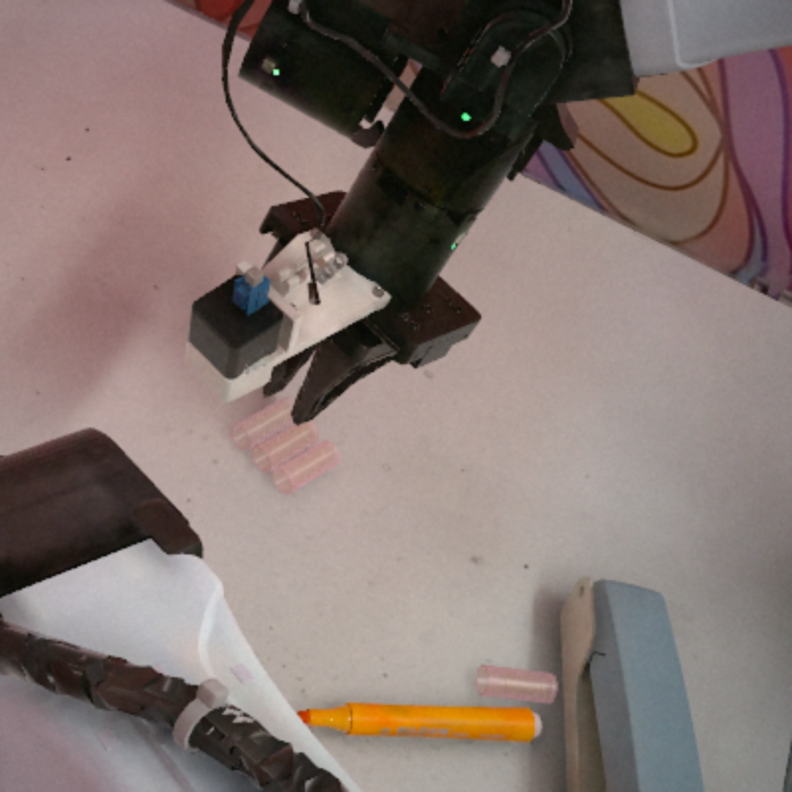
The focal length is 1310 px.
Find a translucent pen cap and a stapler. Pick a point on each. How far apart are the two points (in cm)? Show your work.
Translucent pen cap: pixel (495, 684), depth: about 64.1 cm
Stapler: pixel (622, 743), depth: about 59.2 cm
Offset in the image plane: about 4.9 cm
Depth offset = 64.1 - 59.2 = 4.9 cm
Distance = sqrt(offset in the image plane^2 + depth offset^2) = sqrt(4.9^2 + 4.9^2) = 6.9 cm
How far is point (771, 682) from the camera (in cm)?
69.5
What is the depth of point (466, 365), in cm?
78.1
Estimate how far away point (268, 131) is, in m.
0.866
